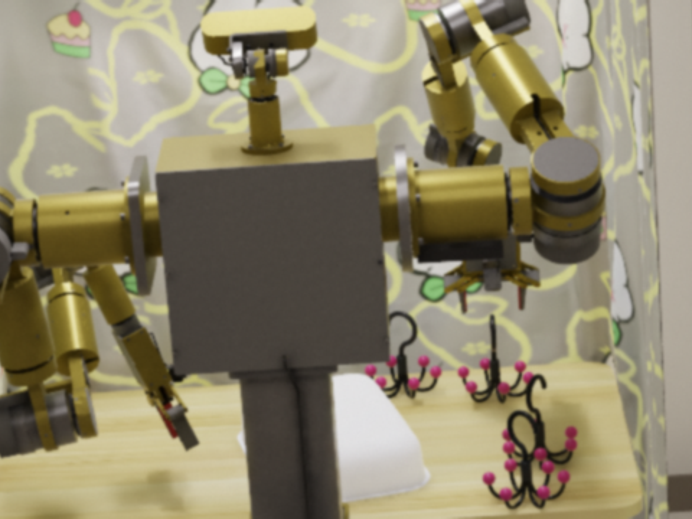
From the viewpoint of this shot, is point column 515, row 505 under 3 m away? no
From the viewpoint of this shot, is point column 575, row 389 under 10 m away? yes
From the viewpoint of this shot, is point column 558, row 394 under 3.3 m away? no
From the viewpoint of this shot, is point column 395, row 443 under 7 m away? yes
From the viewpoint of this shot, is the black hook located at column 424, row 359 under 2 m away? no
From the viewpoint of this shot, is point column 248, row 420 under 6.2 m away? yes
